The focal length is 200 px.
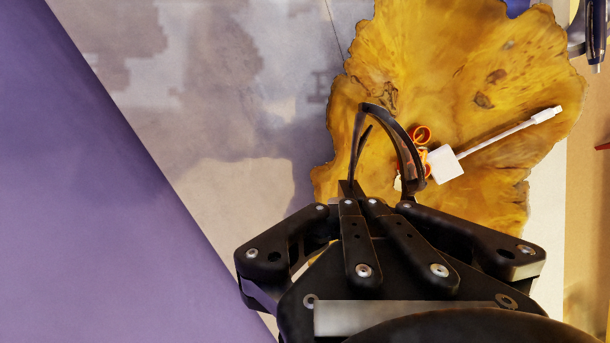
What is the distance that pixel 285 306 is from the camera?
0.210 feet

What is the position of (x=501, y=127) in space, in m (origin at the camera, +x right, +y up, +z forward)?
(0.197, 0.044, 0.203)

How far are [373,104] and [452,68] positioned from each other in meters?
0.109

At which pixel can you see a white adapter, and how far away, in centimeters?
[449, 165], 21.2 centimeters

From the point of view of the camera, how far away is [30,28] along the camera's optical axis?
175 mm

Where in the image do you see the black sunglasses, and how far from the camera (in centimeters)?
(409,155), 15.0 centimeters

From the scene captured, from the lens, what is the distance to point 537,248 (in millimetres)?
82

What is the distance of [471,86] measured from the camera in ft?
0.608

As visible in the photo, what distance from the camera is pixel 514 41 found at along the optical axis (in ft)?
0.529

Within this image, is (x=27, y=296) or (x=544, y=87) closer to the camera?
(x=27, y=296)

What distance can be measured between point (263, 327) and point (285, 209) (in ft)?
0.686

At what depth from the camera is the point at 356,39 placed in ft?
0.499

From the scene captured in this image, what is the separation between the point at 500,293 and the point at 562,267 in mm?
415

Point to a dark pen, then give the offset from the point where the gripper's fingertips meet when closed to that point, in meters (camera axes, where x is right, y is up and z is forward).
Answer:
(600, 13), offset (0.210, 0.147, -0.001)

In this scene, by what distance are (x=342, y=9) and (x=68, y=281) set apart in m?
0.295

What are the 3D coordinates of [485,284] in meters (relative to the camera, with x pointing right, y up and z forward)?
(0.062, -0.039, 0.070)

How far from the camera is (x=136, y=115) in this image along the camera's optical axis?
0.665 ft

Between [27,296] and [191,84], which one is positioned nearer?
[27,296]

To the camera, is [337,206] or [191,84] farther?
[191,84]

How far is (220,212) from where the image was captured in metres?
0.242
